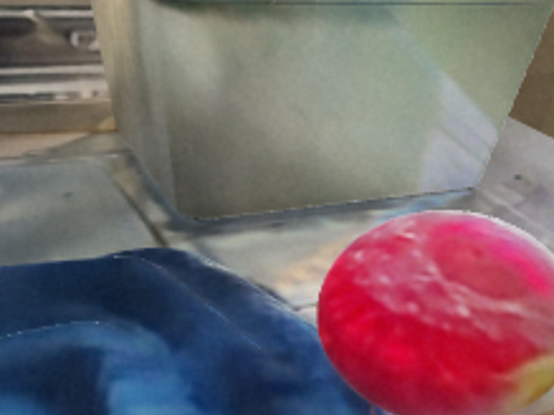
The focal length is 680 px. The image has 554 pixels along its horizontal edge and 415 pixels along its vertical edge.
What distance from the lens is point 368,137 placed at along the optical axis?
0.24 m

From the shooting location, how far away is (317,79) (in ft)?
0.73

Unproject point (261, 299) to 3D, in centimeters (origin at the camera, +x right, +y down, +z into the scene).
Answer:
(-0.4, 2.5, 18.2)

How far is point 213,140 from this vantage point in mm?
219

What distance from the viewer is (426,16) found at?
229 mm

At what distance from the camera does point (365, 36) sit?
22.3cm

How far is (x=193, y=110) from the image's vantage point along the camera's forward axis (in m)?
0.21

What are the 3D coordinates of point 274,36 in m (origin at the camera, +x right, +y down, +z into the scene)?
(-0.001, -0.051, 0.209)

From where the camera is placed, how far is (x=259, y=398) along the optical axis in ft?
0.45

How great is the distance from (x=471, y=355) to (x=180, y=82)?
0.381ft

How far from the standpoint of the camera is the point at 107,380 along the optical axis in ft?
0.44

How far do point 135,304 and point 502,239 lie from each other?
92mm

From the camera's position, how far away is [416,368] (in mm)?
142

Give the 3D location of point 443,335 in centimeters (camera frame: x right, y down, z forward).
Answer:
(3.5, 2.7, 14.4)
